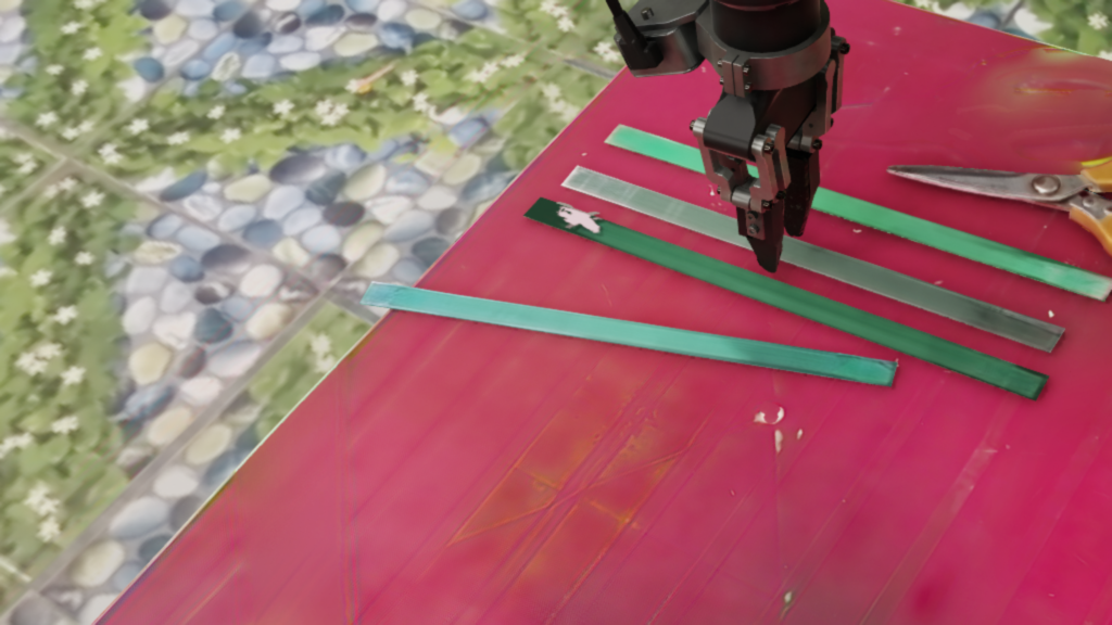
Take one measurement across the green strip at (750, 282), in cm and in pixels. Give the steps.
Physical size ~ 29.9 cm
Opposite edges: (533, 204), (1042, 388)
Apparent size = sqrt((1042 - 533)**2 + (388 - 204)**2) = 541 px
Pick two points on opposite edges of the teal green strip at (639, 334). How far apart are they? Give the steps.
Physical size ~ 29.2 cm
Opposite edges: (365, 291), (894, 374)
Apparent size = sqrt((894 - 365)**2 + (374 - 291)**2) = 535 px
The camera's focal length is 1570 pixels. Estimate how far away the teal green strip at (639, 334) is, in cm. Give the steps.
Distance from the camera = focal length * physical size / apparent size = 1570 * 29.2 / 535 = 85.7 cm
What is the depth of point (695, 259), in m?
0.852
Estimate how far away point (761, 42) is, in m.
0.698
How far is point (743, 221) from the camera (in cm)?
78.9
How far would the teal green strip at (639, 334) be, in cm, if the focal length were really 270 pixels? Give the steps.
Distance from the camera = focal length * physical size / apparent size = 270 * 29.2 / 535 = 14.7 cm
